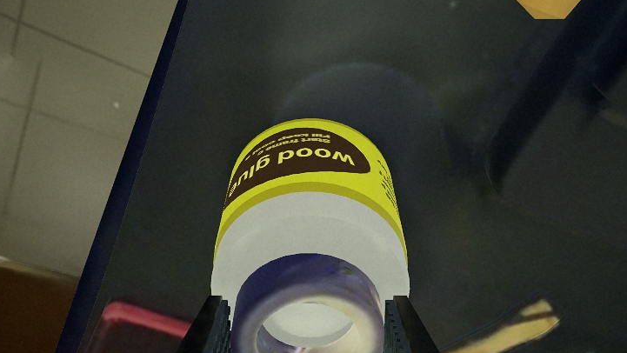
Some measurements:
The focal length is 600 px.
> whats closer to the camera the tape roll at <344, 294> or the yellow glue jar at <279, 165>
The tape roll sits closer.
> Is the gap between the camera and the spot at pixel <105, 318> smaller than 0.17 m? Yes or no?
no
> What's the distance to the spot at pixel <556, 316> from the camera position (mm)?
Roughly 330 mm from the viewpoint.
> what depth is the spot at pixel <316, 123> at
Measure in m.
The camera is 0.267 m from the spot at pixel <316, 123>.
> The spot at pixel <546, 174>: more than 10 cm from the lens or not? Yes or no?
yes
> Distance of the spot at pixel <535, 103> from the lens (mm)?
260 mm from the camera.
